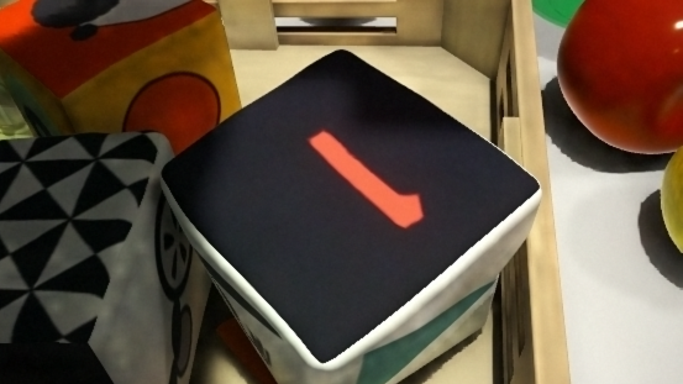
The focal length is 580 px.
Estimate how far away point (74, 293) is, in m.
0.146
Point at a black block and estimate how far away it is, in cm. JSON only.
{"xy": [409, 200], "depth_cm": 15.1}
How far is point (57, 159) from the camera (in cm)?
18.5
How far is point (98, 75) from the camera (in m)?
0.218
